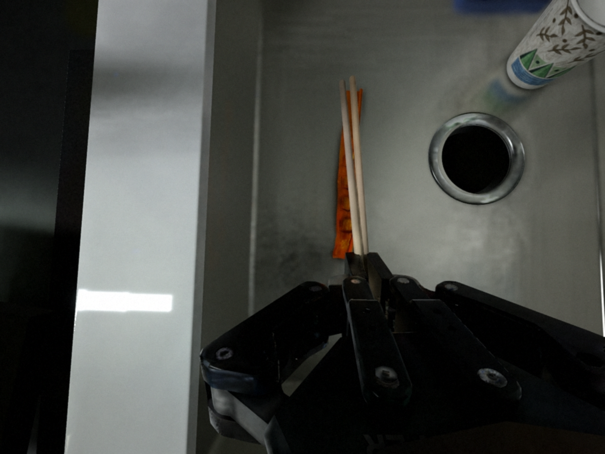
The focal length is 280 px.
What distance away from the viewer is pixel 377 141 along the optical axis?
0.352 metres

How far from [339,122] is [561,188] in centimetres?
28.1

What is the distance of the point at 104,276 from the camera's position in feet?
0.600

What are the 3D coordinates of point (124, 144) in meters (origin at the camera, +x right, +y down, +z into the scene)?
(-0.121, -0.057, 0.188)

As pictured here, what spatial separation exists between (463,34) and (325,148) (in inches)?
9.06

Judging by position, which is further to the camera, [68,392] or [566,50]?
[68,392]

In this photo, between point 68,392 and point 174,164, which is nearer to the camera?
point 174,164

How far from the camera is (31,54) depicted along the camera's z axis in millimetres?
1153

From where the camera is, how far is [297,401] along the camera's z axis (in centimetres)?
6.9

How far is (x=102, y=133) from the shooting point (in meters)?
0.190

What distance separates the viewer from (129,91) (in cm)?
19.1

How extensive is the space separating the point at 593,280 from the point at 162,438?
0.460m

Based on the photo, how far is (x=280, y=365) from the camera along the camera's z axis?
0.103 meters

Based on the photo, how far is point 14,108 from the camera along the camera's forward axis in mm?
1140

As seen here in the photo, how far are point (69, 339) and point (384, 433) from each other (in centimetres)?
140.3

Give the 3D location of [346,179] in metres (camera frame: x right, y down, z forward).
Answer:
(0.054, -0.058, 0.340)

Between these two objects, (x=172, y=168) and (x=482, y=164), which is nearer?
(x=172, y=168)

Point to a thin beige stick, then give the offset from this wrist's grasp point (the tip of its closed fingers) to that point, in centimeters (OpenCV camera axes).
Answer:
[356,125], offset (0.2, -9.5, 2.2)
